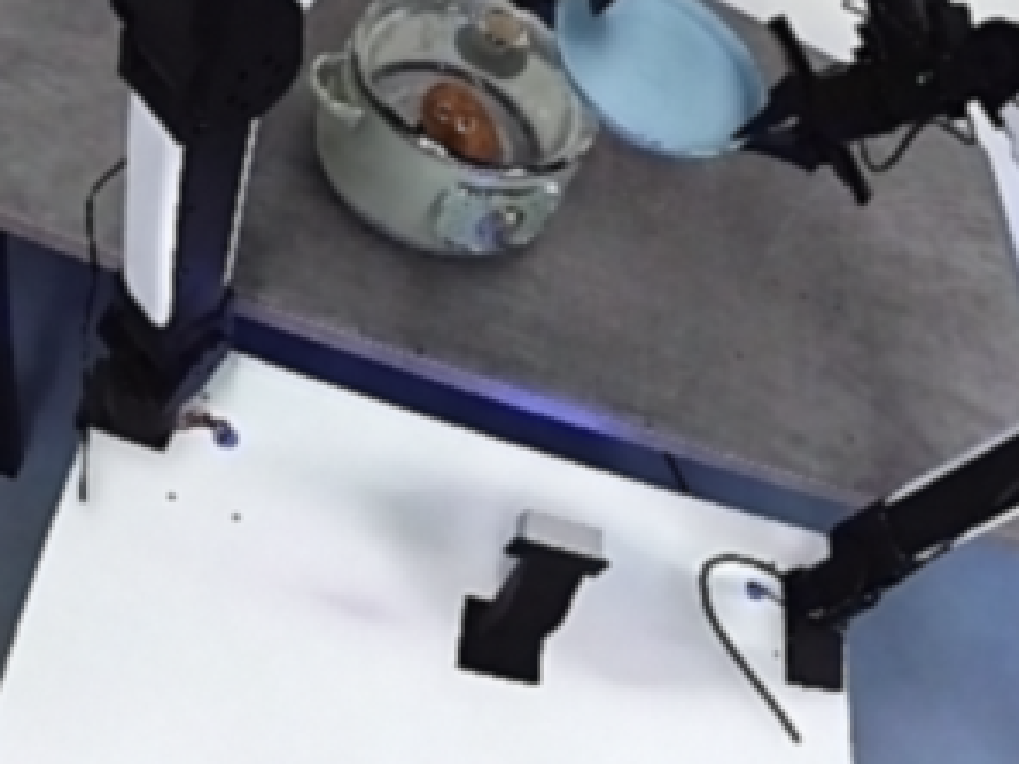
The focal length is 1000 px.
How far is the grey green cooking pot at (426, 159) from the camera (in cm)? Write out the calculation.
Real size ≈ 23.7 cm
Opposite edges: (310, 91), (541, 226)
Size in the image = √((541 − 310)² + (226 − 91)²) = 268 px
Distance = focal length × real size ÷ size in the image = 1000 × 23.7 ÷ 268 = 88.4 cm
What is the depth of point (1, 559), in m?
1.185
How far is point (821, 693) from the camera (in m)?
0.828
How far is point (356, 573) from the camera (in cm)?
69.7
